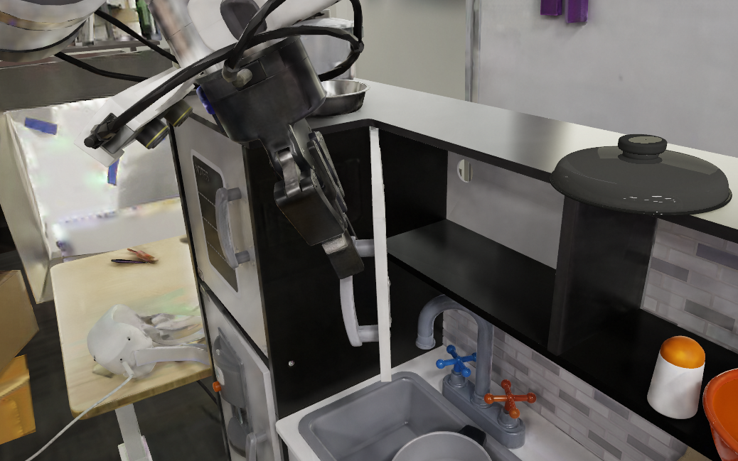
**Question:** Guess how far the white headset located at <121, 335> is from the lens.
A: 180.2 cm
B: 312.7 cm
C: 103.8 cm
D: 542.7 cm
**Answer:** C: 103.8 cm

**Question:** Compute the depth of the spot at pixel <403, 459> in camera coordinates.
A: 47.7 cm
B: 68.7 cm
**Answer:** B: 68.7 cm

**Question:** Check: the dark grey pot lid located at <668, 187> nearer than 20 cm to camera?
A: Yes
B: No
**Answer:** B: No

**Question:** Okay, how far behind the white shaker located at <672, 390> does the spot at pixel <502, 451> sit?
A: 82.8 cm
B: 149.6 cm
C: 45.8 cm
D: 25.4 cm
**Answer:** D: 25.4 cm

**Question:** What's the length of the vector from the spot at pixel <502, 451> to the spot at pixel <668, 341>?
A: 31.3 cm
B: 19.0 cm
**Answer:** A: 31.3 cm

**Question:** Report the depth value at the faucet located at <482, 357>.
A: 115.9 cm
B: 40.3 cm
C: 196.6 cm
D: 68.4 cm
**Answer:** D: 68.4 cm

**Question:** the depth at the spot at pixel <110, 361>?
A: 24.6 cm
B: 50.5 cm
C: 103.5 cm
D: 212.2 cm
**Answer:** C: 103.5 cm

